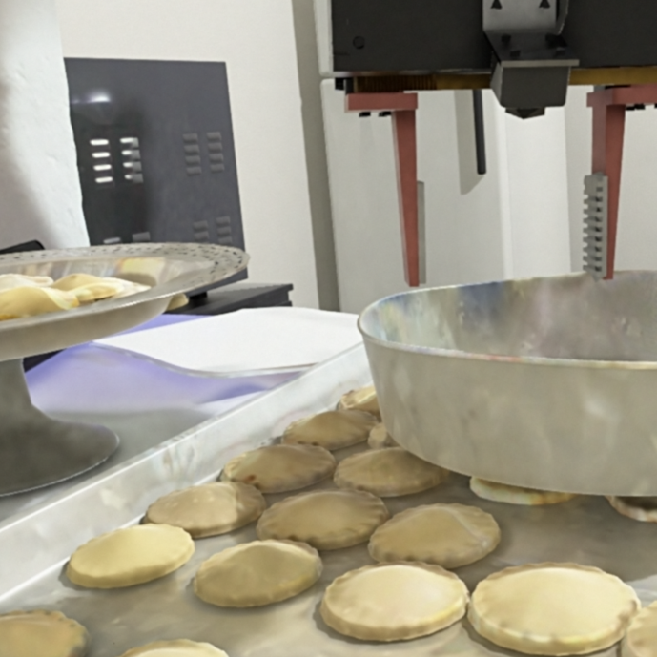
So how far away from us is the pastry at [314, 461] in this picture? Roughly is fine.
48cm

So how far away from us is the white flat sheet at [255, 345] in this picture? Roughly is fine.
76cm

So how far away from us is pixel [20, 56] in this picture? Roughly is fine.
110cm

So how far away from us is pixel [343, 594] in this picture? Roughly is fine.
34cm

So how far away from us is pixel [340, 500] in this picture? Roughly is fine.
42cm

